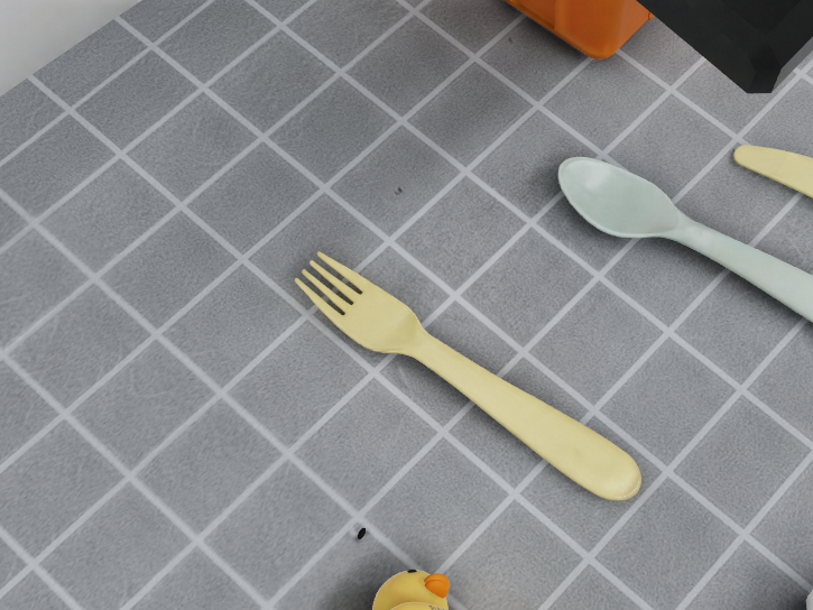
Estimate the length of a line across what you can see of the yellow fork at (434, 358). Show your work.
True span: about 16.4 cm
Edge pixels: (301, 270), (635, 493)
Span in pixels = sqrt((635 - 301)^2 + (493 - 270)^2) = 402 px
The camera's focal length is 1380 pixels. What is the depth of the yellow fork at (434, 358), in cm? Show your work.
Distance from the camera = focal length * true span / span in pixels = 1380 * 16.4 / 402 = 56.3 cm
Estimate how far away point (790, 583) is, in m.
0.528
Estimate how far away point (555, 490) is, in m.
0.541
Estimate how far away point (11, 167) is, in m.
0.595
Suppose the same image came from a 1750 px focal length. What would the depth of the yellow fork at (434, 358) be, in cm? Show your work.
Distance from the camera = focal length * true span / span in pixels = 1750 * 16.4 / 402 = 71.4 cm
